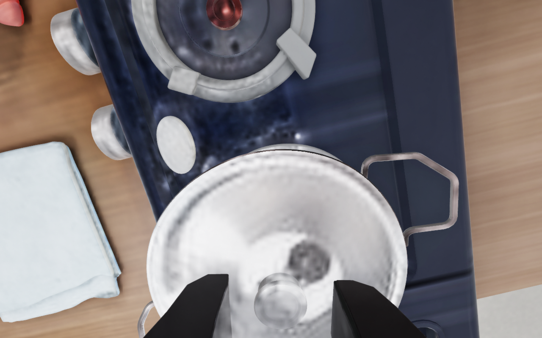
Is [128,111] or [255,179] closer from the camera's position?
[255,179]

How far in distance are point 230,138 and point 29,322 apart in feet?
0.704

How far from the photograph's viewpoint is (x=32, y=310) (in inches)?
7.82

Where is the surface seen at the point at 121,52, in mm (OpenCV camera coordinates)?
(-64, -50, 121)

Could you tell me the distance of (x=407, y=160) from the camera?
135 mm

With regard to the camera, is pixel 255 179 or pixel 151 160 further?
pixel 151 160

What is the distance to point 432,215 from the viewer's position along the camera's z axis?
0.142 m

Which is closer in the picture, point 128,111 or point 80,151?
point 128,111

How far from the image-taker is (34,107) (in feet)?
0.554

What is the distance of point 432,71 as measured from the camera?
0.125 metres

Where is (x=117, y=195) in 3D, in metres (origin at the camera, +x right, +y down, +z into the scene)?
(-0.100, 0.018, 0.183)

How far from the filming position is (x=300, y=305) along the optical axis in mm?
89

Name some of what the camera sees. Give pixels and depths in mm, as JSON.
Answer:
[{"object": "silver pot", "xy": [431, 165], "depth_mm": 96}]

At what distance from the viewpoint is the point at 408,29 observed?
0.396ft

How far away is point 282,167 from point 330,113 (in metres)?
0.054

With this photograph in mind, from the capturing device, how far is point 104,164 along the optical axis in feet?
0.584

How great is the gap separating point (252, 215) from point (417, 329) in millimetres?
53

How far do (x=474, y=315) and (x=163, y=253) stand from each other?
17.2 centimetres
